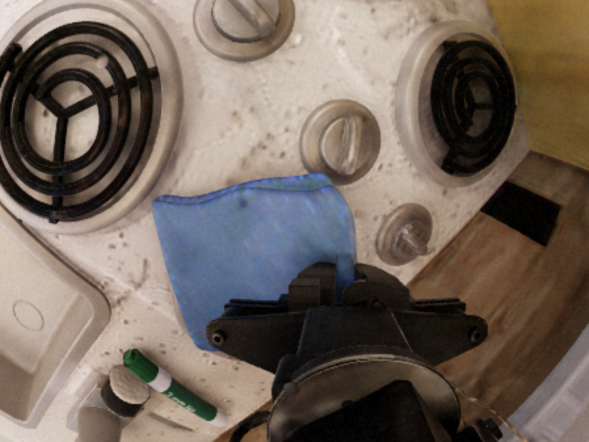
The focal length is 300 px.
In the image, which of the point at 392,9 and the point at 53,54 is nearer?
the point at 53,54

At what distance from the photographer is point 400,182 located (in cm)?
20.1

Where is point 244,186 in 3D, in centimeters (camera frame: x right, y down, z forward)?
(-2.7, -1.8, 15.6)

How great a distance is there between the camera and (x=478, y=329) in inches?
3.26

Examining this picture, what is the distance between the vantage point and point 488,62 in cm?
16.0

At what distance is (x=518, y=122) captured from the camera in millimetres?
217

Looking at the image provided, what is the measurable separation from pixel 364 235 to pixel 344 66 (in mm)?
117

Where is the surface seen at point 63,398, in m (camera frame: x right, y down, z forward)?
(-0.220, 0.156, 0.181)

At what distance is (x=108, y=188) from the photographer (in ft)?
0.42

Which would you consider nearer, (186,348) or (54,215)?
(54,215)

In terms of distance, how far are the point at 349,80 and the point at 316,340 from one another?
0.15 meters

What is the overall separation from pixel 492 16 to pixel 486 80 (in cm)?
7.0

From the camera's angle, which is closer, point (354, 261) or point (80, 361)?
point (354, 261)

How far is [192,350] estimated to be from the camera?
20.3 cm

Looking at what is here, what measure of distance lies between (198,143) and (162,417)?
0.825 feet

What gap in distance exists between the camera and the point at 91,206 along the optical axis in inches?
4.99

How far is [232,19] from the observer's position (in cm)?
12.0
